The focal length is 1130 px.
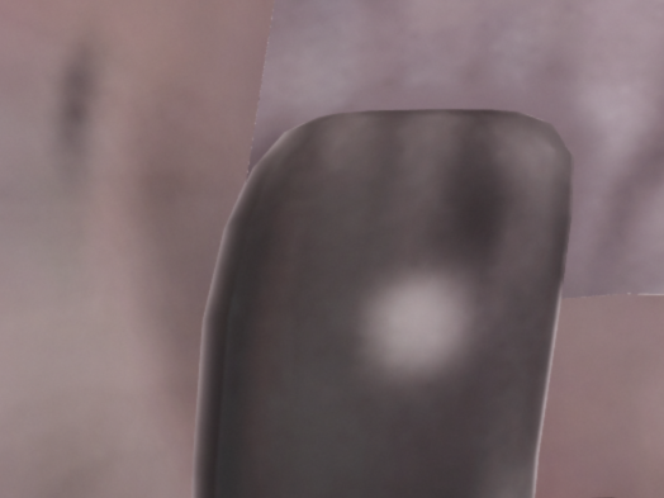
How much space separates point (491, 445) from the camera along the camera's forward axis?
9.6 centimetres

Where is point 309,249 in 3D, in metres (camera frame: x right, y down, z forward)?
(-0.002, 0.000, 0.095)

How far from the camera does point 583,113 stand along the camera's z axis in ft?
0.36

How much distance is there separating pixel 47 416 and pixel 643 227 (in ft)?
0.31

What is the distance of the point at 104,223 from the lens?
170 mm

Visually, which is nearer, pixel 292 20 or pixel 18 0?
pixel 292 20

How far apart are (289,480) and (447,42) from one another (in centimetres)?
4.5

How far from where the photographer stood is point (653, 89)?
0.368ft

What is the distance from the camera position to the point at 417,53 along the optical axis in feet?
0.36

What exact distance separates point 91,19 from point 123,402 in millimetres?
58

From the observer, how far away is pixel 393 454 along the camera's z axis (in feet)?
0.31

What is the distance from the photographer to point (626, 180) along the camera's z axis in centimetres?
11.0

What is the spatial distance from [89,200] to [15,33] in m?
0.03

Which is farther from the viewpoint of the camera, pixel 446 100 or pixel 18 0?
pixel 18 0

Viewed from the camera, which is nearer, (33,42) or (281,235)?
(281,235)

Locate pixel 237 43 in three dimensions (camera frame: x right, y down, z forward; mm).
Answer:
(-15, -32, 175)

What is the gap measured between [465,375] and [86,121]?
0.307 ft

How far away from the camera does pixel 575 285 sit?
0.353 ft

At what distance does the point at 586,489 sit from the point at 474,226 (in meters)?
0.10

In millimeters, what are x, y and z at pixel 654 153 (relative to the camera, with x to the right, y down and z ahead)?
(32, -9, 111)

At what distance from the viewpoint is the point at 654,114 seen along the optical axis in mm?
112
